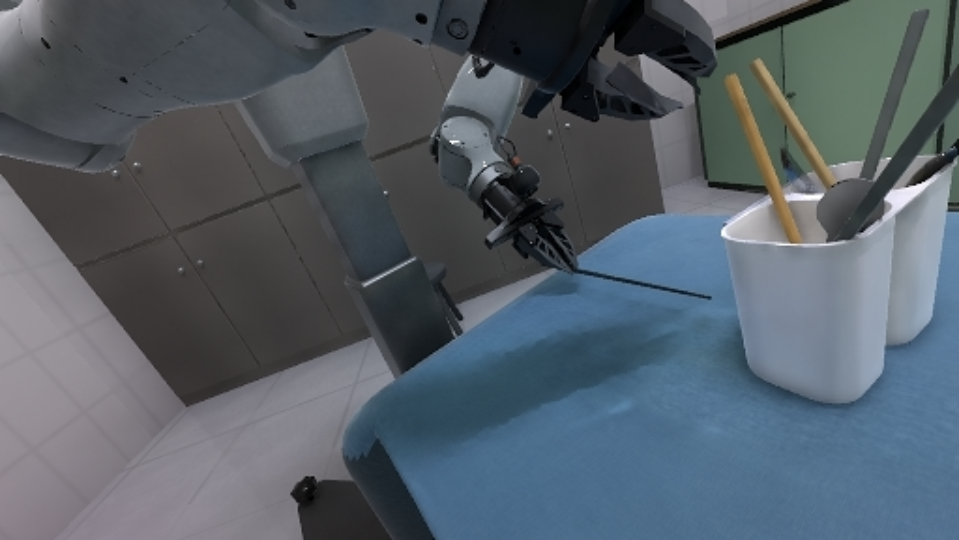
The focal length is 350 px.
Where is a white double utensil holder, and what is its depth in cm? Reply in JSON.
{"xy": [879, 297], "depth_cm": 22.1}
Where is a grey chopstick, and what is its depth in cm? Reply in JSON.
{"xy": [918, 19], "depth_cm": 20.3}
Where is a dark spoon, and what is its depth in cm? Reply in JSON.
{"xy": [941, 160], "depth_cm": 23.0}
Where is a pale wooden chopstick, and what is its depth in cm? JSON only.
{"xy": [796, 130], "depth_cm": 28.9}
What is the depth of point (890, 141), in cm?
126.2
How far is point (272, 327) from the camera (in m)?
1.81
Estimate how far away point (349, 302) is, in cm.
182.8
